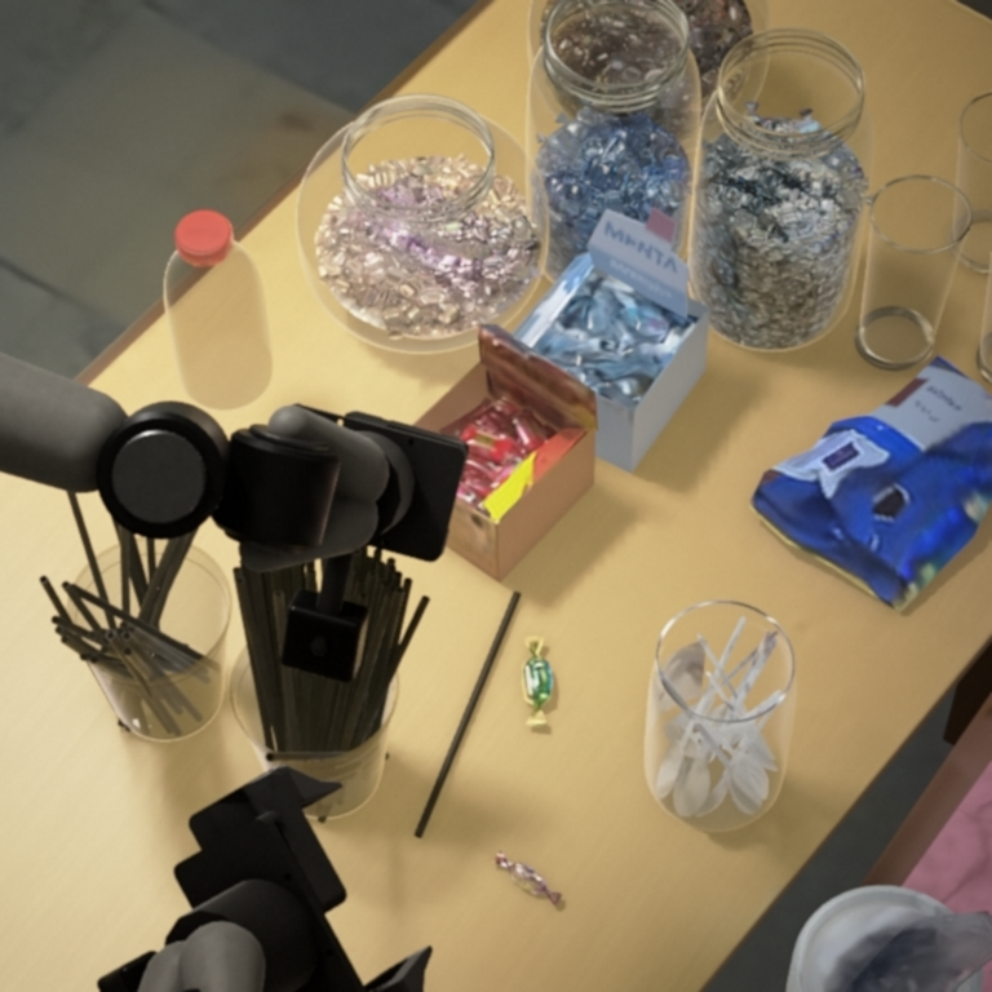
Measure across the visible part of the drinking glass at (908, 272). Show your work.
Real size ≈ 6.1 cm
Edges: (866, 259), (950, 286)
Size in pixels = sqrt((950 - 866)^2 + (286 - 259)^2) = 88 px
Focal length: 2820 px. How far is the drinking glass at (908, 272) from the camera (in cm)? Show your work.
Depth = focal length * real size / size in pixels = 2820 * 6.1 / 88 = 195.5 cm
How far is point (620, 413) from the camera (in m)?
1.963
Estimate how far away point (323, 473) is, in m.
1.416
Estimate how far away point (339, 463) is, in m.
1.428
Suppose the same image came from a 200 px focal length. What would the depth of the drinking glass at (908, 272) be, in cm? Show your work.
Depth = focal length * real size / size in pixels = 200 * 6.1 / 88 = 13.9 cm
